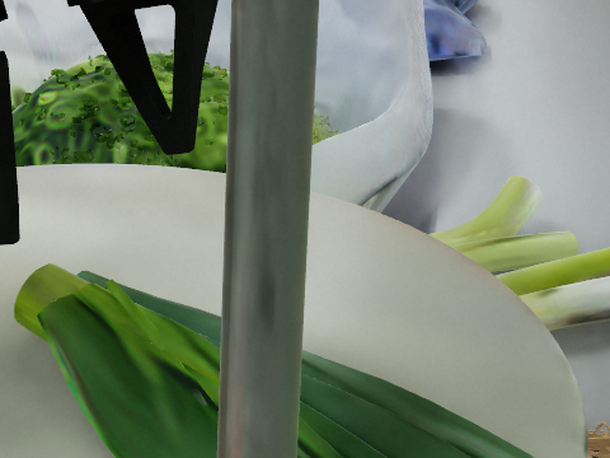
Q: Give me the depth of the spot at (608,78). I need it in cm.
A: 158 cm
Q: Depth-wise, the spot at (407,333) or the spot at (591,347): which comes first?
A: the spot at (407,333)
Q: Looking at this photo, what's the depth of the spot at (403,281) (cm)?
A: 117 cm
